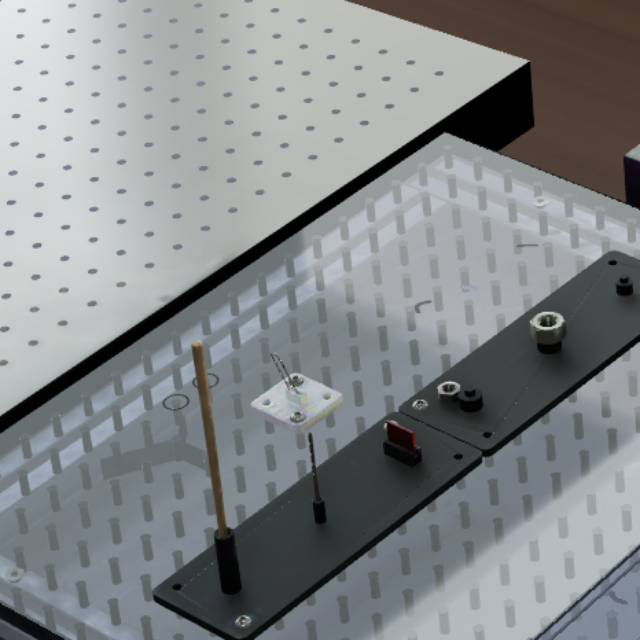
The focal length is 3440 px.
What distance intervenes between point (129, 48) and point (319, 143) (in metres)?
0.191

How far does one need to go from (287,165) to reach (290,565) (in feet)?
1.370

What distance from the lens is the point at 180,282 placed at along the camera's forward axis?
2.115 m

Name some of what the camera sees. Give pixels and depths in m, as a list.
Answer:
- small white square plate [279, 408]: 1.984 m
- black plate [526, 374]: 1.989 m
- wooden stick [213, 473]: 1.800 m

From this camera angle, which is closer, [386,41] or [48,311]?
[48,311]

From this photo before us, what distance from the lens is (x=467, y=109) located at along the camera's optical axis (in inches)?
88.91

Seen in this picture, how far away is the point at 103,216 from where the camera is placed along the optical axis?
2.184m

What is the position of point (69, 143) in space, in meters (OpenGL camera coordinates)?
(-0.164, 0.116, -2.260)

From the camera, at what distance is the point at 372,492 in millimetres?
1912

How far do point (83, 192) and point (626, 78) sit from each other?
1.600m

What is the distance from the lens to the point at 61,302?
210.9cm

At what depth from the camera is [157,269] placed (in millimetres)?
2129

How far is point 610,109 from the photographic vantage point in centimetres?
367.6

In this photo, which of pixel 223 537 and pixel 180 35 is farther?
pixel 180 35

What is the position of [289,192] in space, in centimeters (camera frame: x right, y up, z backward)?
(-2.0, 8.1, -218.7)

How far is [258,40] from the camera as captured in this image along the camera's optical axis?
234.7 centimetres

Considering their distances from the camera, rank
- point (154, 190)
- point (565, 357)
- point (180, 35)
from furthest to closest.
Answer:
point (180, 35) > point (154, 190) > point (565, 357)

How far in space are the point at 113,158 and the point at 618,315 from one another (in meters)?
0.389
